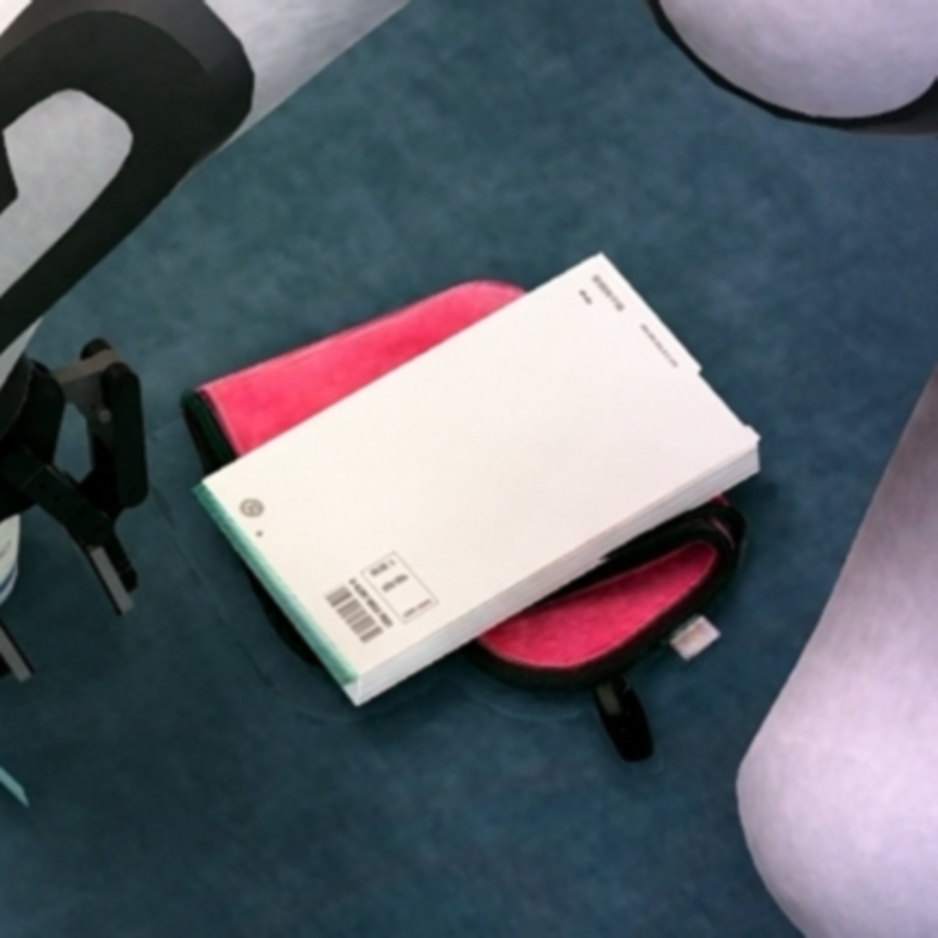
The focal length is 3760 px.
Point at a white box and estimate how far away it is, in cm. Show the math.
Location: (580, 357)
Endpoints: (273, 596), (688, 353)
Size in pixels = sqrt((688 - 273)**2 + (596 - 353)**2) = 481 px
True size ~ 19.8 cm
Distance from the camera = focal length * true size / size in pixels = 3760 * 19.8 / 481 = 154.8 cm
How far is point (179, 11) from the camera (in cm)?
94.4
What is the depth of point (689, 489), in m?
1.483
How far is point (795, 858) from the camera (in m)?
1.022
